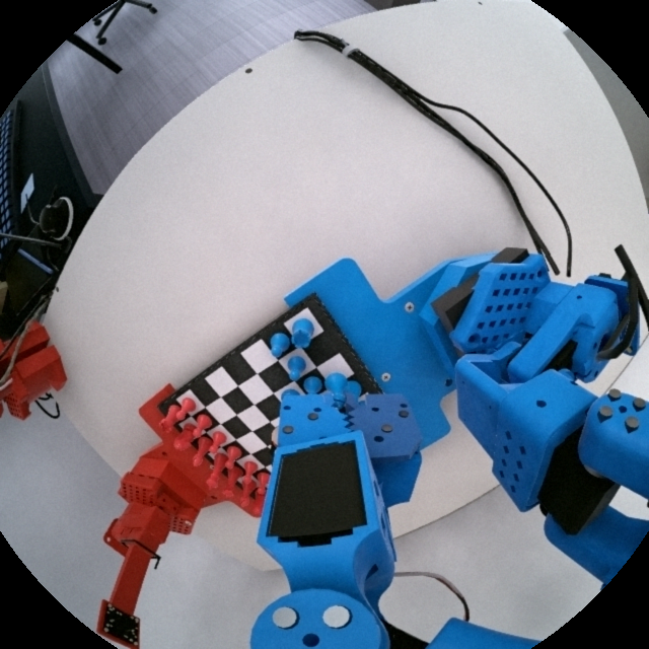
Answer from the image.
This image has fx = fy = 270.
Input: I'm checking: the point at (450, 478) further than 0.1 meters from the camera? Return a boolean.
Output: True
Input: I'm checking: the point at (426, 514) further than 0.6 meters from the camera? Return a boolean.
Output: False
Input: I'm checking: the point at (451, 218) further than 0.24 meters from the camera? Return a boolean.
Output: False
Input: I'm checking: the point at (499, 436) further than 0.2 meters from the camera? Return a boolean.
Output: False
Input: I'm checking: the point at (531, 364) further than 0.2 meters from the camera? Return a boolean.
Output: False
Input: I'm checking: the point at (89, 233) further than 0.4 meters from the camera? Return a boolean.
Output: False
